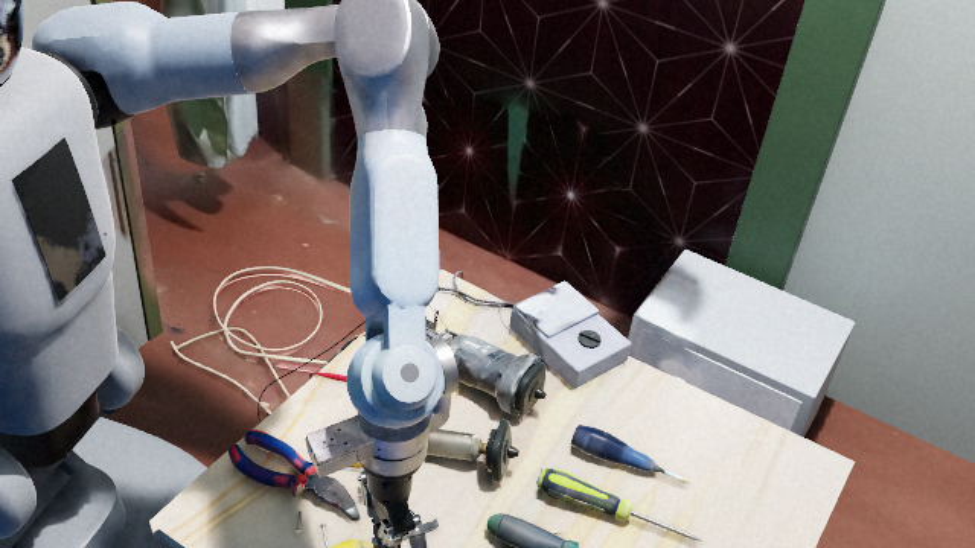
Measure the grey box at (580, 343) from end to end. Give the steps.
True size ≈ 16.0 cm
Endpoints: (530, 296), (609, 371)
Size in the image = √((609 − 530)² + (371 − 296)²) = 109 px
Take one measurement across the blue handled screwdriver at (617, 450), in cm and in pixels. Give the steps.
True size ≈ 15.9 cm
Endpoints: (574, 433), (688, 479)
Size in the image = √((688 − 574)² + (479 − 433)²) = 123 px
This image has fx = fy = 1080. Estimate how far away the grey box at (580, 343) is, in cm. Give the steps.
Distance from the camera = focal length × true size / size in the image = 1080 × 16.0 / 109 = 158.5 cm
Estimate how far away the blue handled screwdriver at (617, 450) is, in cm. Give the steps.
Distance from the camera = focal length × true size / size in the image = 1080 × 15.9 / 123 = 139.6 cm
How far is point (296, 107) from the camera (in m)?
2.60
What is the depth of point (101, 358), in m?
1.22
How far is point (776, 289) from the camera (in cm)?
210.6
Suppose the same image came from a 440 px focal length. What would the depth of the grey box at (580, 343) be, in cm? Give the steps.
Distance from the camera = focal length × true size / size in the image = 440 × 16.0 / 109 = 64.6 cm
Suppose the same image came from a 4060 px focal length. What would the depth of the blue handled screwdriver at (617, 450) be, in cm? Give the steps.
Distance from the camera = focal length × true size / size in the image = 4060 × 15.9 / 123 = 524.8 cm
